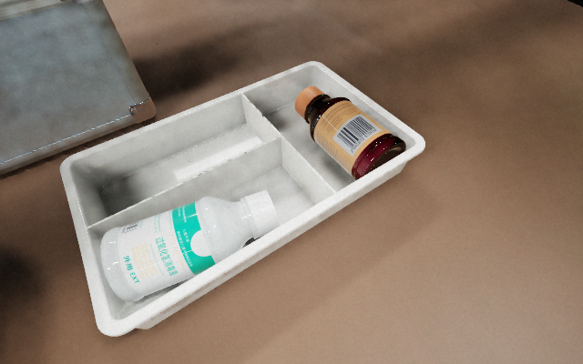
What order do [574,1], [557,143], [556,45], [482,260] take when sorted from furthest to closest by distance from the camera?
[574,1] > [556,45] > [557,143] > [482,260]

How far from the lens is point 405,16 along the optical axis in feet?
1.36

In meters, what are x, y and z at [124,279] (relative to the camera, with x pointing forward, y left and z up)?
(0.156, 0.089, -0.052)

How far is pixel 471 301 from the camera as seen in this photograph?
0.602 ft

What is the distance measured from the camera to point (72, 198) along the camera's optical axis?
0.631ft

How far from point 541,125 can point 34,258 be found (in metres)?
0.44

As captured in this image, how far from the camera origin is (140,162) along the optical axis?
9.63 inches

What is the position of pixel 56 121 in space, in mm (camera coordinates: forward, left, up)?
(243, 195, 50)

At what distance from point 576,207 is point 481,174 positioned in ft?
0.22

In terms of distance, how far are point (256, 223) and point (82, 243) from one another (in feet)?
0.34

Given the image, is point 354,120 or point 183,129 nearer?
point 354,120

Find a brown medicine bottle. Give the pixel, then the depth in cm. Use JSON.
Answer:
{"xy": [355, 146], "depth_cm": 20.9}

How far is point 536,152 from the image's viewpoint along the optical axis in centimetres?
25.8

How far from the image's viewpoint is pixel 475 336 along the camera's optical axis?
17.2cm

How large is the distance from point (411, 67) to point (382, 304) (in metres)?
0.28

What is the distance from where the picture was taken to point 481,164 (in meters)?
0.25

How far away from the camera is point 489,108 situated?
29.4 cm

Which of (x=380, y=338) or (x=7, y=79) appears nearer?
(x=380, y=338)

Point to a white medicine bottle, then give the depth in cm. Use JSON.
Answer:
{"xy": [133, 259], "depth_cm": 15.7}
